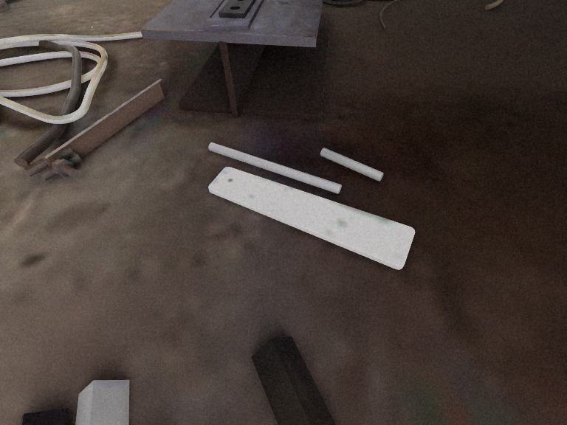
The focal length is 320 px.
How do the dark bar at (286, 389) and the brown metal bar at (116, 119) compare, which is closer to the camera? dark bar
